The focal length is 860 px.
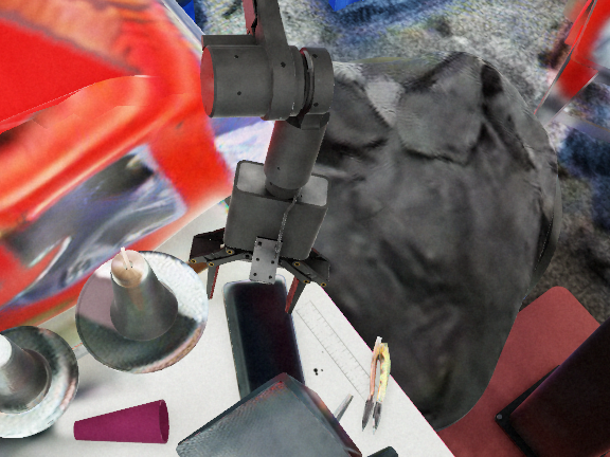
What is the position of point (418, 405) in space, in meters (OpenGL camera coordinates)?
(0.190, -0.296, -1.434)

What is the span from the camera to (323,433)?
759 mm

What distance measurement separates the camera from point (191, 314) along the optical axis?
0.846 meters

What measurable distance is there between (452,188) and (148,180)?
2.664ft

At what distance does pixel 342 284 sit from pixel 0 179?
0.802 meters

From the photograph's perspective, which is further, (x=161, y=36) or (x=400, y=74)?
(x=400, y=74)

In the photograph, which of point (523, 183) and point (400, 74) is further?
point (400, 74)

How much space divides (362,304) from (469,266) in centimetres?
22.2

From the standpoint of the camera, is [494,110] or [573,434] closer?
[573,434]

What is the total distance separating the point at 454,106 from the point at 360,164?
241 millimetres

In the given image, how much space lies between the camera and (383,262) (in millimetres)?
1488

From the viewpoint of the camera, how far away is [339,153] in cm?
163.5

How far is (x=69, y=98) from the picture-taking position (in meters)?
0.782

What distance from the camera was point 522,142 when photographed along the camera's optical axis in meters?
1.711

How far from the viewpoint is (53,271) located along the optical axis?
3.111 ft

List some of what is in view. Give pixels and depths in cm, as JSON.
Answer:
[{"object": "magenta thread cone", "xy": [138, 417], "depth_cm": 96.0}, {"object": "thread stand", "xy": [92, 298], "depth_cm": 84.9}, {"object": "dark grey cone", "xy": [15, 391], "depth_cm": 76.2}]

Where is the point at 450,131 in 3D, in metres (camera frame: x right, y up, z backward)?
(0.280, 0.186, -1.650)

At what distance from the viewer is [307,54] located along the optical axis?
0.722 meters
